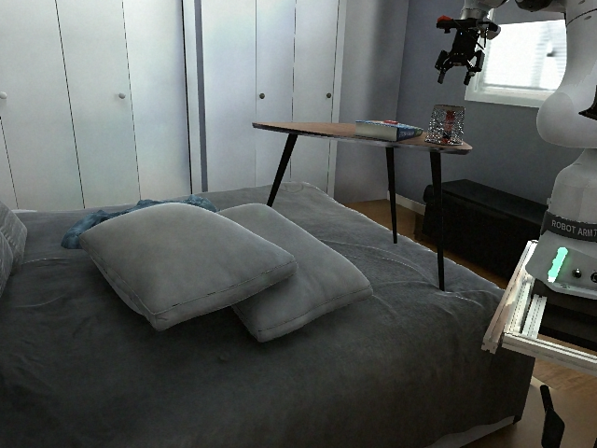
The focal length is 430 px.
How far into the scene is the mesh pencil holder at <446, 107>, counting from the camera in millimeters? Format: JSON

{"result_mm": 1388}

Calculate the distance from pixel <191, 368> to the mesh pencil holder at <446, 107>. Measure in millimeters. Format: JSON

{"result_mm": 1086}

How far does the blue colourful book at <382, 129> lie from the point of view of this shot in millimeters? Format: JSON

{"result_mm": 1423}

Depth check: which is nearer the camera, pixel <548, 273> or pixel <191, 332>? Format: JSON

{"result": "pixel <548, 273>"}

